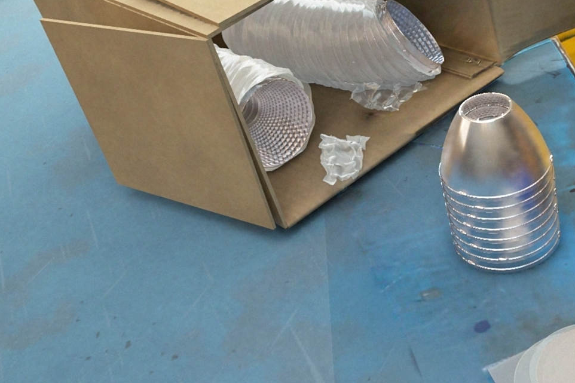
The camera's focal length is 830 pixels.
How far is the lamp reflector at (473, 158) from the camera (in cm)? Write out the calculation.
True size ≈ 6.7 cm
Edge pixels: (439, 178), (534, 124)
Size in the image = √((534 − 439)² + (178 − 124)²) = 109 px
Distance = focal length × true size ÷ size in the image = 830 × 6.7 ÷ 109 = 51.0 cm
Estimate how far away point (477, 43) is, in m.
0.727
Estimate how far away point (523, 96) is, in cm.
69.3
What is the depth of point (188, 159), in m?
0.608
